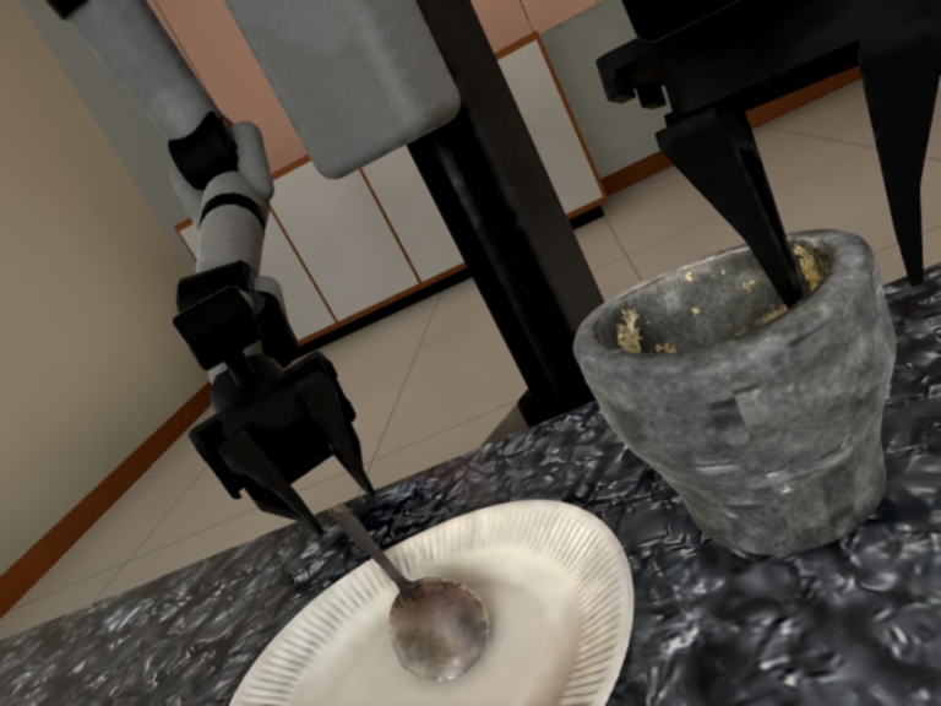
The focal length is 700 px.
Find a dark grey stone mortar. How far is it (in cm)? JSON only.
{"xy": [727, 446], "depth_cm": 22.4}
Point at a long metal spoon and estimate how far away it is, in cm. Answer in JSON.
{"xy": [457, 628], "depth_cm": 28.3}
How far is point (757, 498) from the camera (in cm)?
24.1
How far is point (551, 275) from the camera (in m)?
0.838
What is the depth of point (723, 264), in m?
0.293
